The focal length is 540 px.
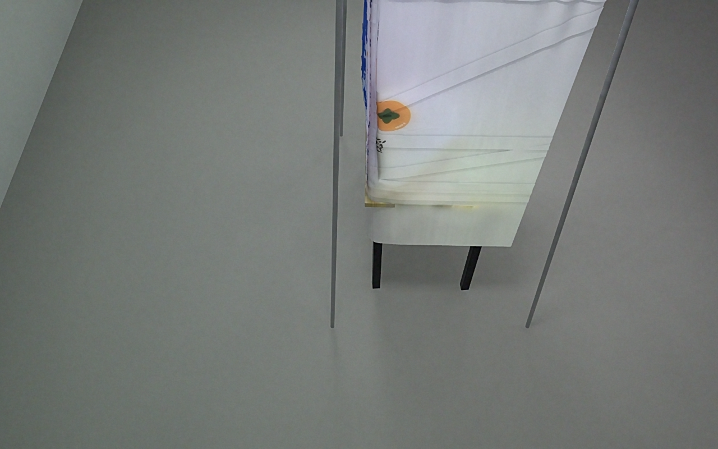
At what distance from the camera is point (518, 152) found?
1.92 meters

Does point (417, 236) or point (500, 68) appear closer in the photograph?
point (500, 68)

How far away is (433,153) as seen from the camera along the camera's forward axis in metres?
1.94

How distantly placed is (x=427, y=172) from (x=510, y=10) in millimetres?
678

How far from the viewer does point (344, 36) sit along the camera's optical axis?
2.82 m

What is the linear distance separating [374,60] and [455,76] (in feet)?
0.83

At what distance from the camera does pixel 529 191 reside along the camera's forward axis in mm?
2081

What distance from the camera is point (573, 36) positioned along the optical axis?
5.070 feet

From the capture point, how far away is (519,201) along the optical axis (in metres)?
2.13

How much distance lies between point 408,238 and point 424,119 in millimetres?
686

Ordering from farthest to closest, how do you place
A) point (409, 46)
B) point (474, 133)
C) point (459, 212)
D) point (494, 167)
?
point (459, 212) > point (494, 167) > point (474, 133) > point (409, 46)

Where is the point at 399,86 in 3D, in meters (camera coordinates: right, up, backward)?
(0.126, 0.435, -1.699)

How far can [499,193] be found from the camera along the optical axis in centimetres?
209.4

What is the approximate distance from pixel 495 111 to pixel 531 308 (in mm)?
1131

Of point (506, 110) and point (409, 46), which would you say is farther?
point (506, 110)

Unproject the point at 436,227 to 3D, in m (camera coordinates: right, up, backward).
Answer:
(0.329, -0.013, -2.285)

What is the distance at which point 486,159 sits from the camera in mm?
1952
